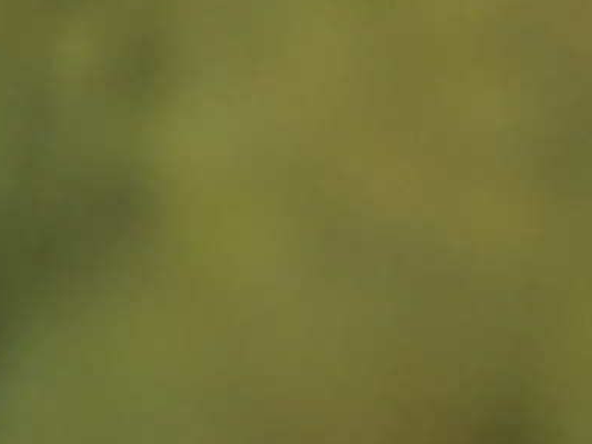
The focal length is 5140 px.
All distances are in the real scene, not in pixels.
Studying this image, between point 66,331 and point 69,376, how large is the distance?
0.04 meters

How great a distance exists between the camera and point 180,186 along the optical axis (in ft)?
13.65

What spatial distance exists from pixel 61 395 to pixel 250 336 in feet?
0.53

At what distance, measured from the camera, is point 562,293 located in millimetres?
4218

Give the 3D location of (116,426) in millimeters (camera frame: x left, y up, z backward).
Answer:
(146, -166, -4188)

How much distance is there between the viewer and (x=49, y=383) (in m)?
4.17

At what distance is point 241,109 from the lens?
13.640ft

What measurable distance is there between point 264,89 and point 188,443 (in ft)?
0.98

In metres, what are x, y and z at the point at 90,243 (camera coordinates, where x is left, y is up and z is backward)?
(0.166, -0.017, -4.160)

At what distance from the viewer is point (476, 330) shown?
4.21m

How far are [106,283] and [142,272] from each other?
31 millimetres

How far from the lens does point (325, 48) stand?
415.8 centimetres

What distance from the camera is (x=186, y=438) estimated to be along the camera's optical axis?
4.20 metres

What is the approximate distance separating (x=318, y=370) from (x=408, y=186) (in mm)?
167

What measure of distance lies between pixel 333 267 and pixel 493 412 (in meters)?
0.18

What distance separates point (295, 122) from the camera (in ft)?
13.66

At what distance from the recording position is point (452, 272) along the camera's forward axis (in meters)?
4.20

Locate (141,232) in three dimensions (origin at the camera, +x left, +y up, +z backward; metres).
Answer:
(0.125, -0.009, -4.164)
